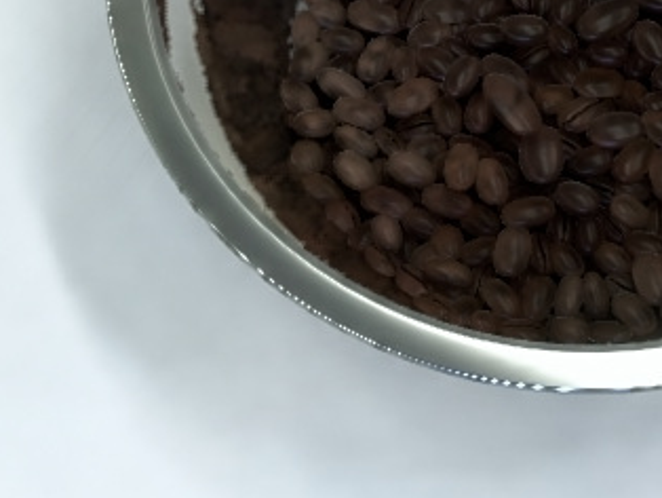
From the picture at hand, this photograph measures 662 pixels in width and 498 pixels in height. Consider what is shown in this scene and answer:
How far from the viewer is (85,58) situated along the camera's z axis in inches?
32.60

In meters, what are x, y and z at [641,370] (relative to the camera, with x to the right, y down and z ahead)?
(0.063, 0.025, 0.719)

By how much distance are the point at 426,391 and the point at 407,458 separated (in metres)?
0.017

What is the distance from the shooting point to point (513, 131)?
79.4cm

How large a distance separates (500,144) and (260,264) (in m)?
0.099

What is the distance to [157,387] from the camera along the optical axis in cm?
79.6

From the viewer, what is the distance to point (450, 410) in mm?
796

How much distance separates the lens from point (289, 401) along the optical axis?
0.795 m

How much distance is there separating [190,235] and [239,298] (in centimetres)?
1.9

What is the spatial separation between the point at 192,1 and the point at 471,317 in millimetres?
94

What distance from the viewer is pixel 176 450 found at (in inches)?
31.09

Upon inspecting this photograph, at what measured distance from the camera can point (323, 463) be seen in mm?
790

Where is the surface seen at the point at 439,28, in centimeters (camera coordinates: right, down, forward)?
(2.5, -5.1, 81.5)

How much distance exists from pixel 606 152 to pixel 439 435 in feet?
0.243

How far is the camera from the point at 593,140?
79.7 cm

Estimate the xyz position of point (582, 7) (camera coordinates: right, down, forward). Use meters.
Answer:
(0.058, -0.056, 0.818)

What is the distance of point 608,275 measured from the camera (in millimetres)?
794
